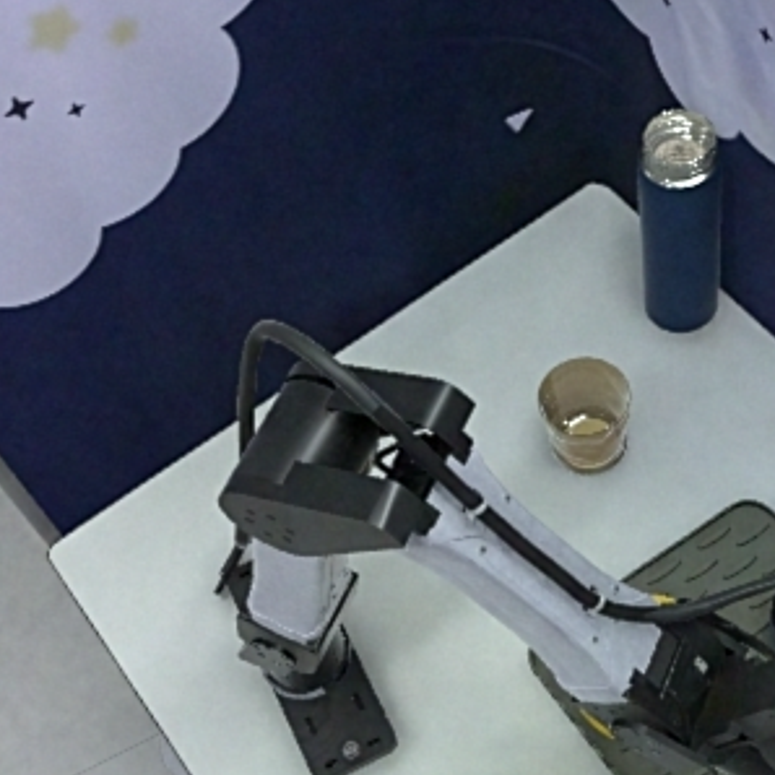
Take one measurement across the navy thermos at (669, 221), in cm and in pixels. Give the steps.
Physical size: about 6.2 cm
Opposite edges: (640, 221), (719, 221)
Apparent size = 719 - 640 = 79 px
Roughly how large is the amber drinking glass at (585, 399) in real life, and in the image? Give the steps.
Physical size: about 9.7 cm
Opposite edges: (585, 356), (585, 475)
Apparent size = 475 - 356 = 119 px
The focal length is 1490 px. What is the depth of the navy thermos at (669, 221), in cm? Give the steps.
Depth = focal length * physical size / apparent size = 1490 * 6.2 / 79 = 116.9 cm
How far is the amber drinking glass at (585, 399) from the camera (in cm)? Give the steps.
Depth = focal length * physical size / apparent size = 1490 * 9.7 / 119 = 121.5 cm
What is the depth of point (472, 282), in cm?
134.5
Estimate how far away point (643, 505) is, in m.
1.21
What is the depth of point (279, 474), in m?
0.79
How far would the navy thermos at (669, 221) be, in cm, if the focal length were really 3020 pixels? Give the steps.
Depth = focal length * physical size / apparent size = 3020 * 6.2 / 79 = 237.0 cm
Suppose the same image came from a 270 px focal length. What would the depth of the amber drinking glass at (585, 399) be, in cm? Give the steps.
Depth = focal length * physical size / apparent size = 270 * 9.7 / 119 = 22.0 cm
